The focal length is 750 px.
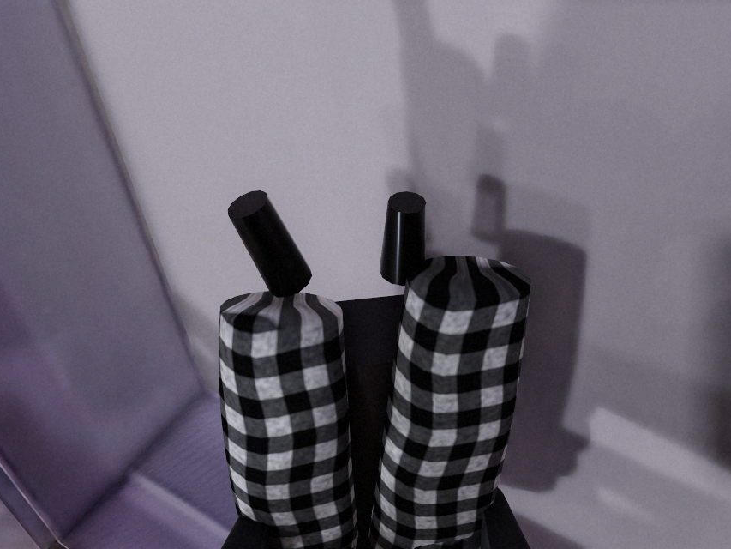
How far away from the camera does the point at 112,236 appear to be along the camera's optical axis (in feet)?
0.574

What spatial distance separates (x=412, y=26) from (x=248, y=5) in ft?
0.099

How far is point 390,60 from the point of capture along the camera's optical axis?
0.360 feet

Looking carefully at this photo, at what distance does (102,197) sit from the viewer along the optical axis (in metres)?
0.169

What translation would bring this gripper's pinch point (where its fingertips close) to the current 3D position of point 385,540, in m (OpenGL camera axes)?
(0.001, -0.004, 0.006)

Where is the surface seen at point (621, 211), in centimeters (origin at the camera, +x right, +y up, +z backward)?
(3.6, 0.9, -10.3)

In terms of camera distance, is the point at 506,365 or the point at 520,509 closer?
the point at 506,365

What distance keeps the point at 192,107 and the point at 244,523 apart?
0.078m

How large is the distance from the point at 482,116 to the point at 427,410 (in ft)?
0.139

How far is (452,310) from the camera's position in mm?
88

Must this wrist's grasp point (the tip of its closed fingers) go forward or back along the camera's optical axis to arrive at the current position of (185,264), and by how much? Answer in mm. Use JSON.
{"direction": "forward", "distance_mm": 63}

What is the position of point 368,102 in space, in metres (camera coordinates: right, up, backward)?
(0.000, 0.027, -0.117)

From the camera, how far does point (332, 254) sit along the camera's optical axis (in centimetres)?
14.8

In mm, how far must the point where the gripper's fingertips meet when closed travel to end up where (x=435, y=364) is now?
41

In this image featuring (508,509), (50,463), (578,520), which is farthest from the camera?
(50,463)

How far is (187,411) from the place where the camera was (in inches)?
8.71

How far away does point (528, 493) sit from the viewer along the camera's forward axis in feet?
0.535

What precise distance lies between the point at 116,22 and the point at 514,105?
0.264 ft

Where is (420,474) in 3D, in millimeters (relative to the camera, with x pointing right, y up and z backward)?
(8, -28, -103)

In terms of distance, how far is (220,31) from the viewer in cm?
12.6

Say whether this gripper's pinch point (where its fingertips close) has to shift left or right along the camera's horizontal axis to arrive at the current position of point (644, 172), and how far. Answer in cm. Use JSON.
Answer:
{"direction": "right", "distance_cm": 3.5}

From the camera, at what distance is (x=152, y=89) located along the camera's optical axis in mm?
147

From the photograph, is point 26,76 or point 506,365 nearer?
point 506,365

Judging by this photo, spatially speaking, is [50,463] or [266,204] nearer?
[266,204]

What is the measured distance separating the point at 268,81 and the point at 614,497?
0.103 metres

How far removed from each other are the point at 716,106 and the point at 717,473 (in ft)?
0.226

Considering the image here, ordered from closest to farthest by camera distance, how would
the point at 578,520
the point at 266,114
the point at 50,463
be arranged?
the point at 266,114 → the point at 578,520 → the point at 50,463
